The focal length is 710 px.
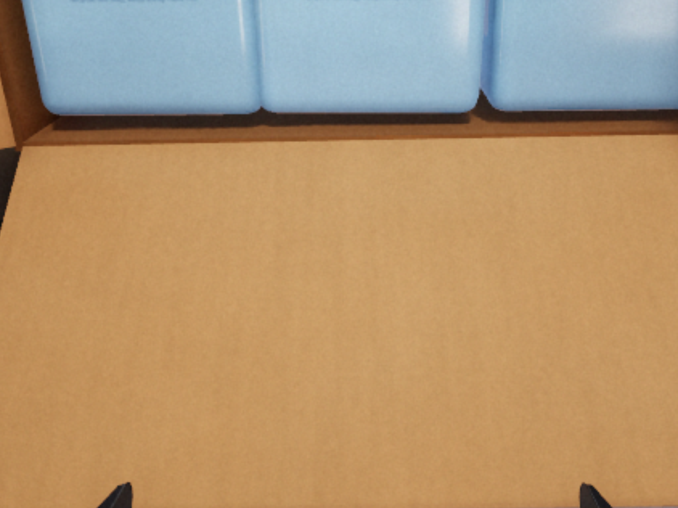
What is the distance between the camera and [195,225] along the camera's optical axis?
0.247 m

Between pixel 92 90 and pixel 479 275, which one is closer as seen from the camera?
pixel 479 275

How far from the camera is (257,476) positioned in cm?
21.0

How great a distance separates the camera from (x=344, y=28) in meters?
0.248

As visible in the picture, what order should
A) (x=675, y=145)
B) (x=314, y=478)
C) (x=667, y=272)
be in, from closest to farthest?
1. (x=314, y=478)
2. (x=667, y=272)
3. (x=675, y=145)

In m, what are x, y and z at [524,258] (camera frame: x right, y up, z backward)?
(0.062, -0.001, -0.235)

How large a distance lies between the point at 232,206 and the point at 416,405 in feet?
0.306

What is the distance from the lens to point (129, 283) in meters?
0.239

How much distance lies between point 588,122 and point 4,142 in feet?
0.707

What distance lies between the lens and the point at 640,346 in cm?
22.0

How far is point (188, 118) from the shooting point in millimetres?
288

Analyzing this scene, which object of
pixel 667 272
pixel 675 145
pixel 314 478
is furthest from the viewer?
pixel 675 145

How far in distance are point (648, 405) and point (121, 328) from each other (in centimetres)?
16.5

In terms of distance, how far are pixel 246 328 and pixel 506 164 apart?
10.8 cm

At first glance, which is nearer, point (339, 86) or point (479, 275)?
point (479, 275)

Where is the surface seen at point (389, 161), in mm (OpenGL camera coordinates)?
(18, 33, -254)

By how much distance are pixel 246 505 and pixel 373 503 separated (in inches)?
1.42

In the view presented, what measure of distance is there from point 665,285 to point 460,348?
7.1cm

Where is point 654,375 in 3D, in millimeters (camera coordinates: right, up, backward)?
(97, -37, -216)

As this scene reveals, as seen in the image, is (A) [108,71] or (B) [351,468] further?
(A) [108,71]

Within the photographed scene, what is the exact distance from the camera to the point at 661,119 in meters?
0.265

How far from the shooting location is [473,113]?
0.281 meters

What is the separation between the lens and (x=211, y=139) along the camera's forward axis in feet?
0.857
